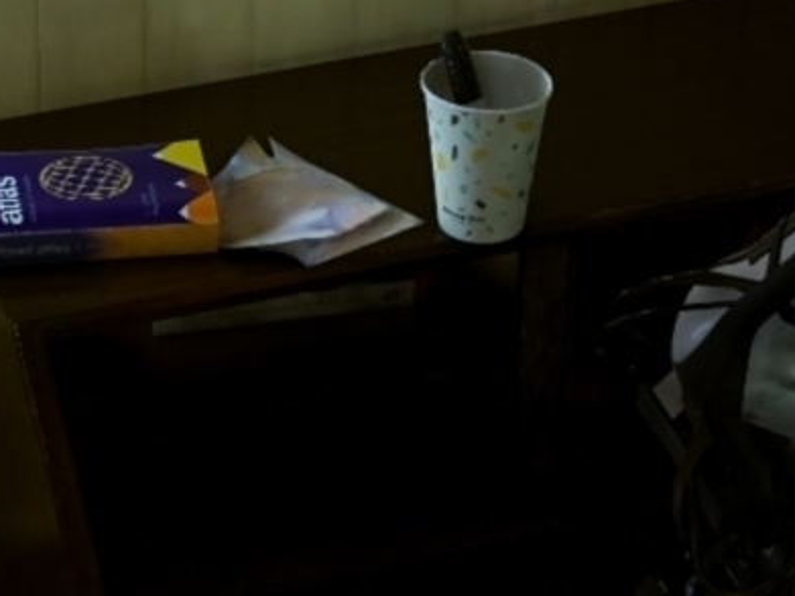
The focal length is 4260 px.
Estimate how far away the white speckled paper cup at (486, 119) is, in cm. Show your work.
Real size ≈ 13.3 cm
Opposite edges: (486, 50), (486, 244)
Apparent size = 244 - 50 = 194 px
Depth = focal length · real size / apparent size = 4260 · 13.3 / 194 = 292.1 cm
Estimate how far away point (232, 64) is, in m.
3.166
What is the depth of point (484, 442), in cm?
309.7
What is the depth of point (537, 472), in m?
3.069
